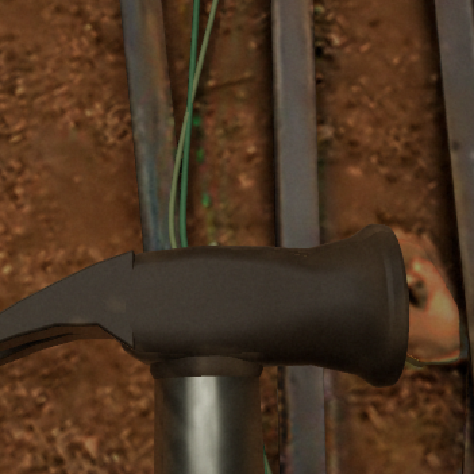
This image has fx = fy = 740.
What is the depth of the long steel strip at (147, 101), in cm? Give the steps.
Physical size: about 1.9 cm
Edges: (129, 104), (172, 99)
Size in pixels = sqrt((172 - 129)^2 + (104 - 99)^2) = 43 px
Distance = focal length * physical size / size in pixels = 740 * 1.9 / 43 = 32.7 cm
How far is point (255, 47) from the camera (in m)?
0.33
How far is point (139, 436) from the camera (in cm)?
30.7
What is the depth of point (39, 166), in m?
0.33
